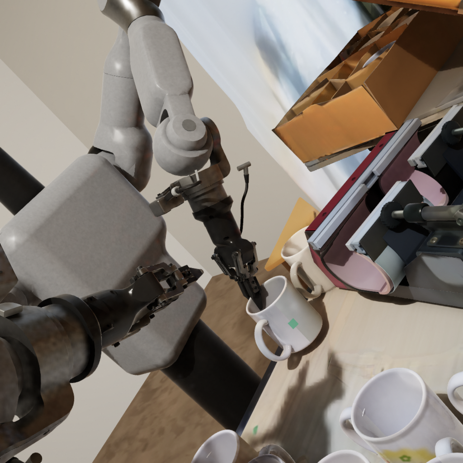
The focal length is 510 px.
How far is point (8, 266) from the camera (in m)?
0.40
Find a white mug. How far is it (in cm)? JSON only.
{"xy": [295, 322], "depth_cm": 79.8}
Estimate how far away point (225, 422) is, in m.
1.05
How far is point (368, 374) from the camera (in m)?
0.70
